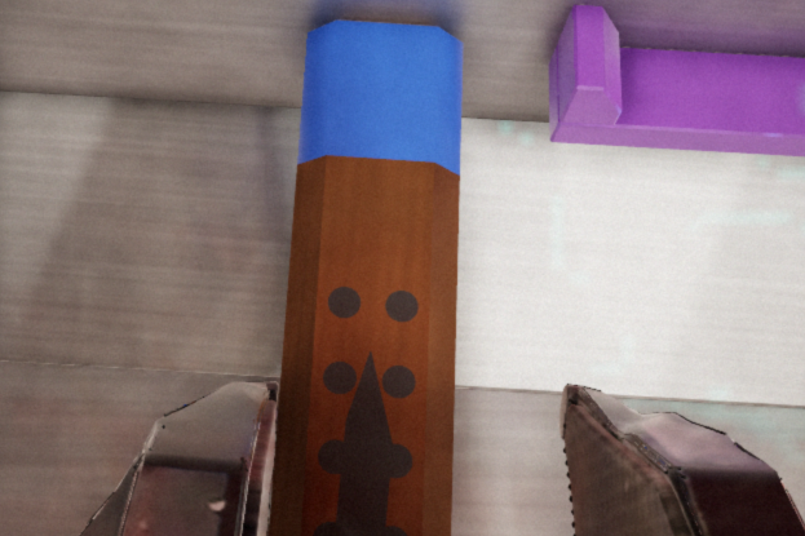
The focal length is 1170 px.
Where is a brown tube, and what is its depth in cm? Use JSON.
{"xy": [386, 275], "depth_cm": 11.5}
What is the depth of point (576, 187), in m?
0.146
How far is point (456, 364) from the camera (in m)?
0.146
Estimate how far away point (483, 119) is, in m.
0.147
